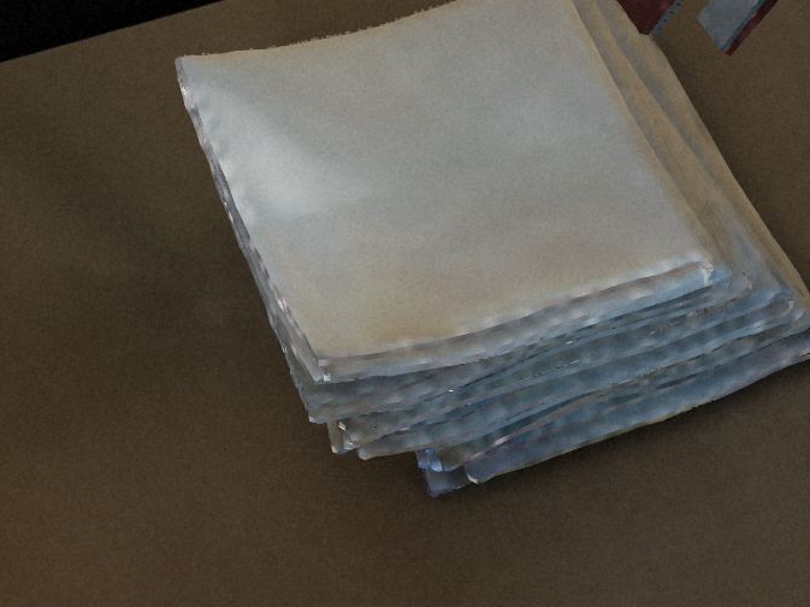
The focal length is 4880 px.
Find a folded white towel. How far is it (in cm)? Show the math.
Location: (559, 212)
Endpoints: (236, 239), (629, 111)
Span in the image = √((629 - 236)² + (239 - 111)²) = 413 px
Real span ≈ 15.5 cm
Depth = focal length × real span / span in the image = 4880 × 15.5 / 413 = 183.1 cm
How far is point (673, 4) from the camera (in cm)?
173.8
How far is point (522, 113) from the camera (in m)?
1.789
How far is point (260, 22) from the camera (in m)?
1.942
